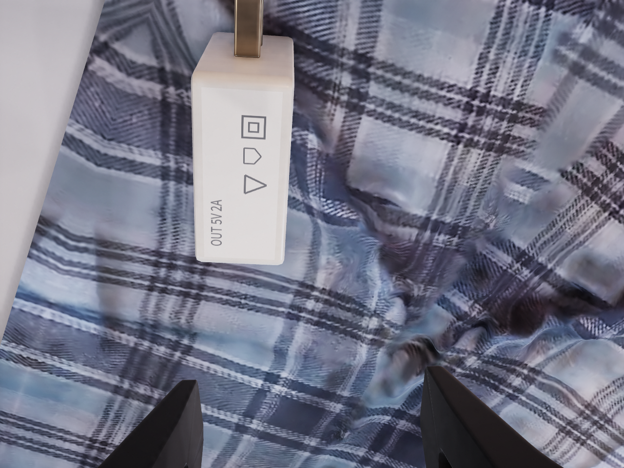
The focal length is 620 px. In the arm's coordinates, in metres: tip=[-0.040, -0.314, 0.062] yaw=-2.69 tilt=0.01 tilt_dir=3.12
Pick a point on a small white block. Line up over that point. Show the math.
Small white block: at (242, 200)
Going straight down, the gripper lands at: (302, 183)
Offset right in the image ≈ -0.015 m
Offset up in the image ≈ 0.016 m, after correcting for the viewing angle (in raw pixels, the point is below the landing spot)
Image right, in the arm's axes = (cos(yaw), sin(yaw)) = (cos(-2.69), sin(-2.69)) = (-0.900, -0.436)
Image up, in the arm's axes = (-sin(yaw), cos(yaw)) = (0.436, -0.900)
Move = offset right × image right + offset up × image up = -0.015 × (-0.900, -0.436) + 0.016 × (0.436, -0.900) = (0.020, -0.008) m
New position = tip + move = (-0.040, -0.314) + (0.020, -0.008) = (-0.020, -0.322) m
Distance to move = √(0.020² + (-0.008)²) = 0.022 m
Lined up before the move (within 0.02 m)? 0.022 ≥ 0.02, so no
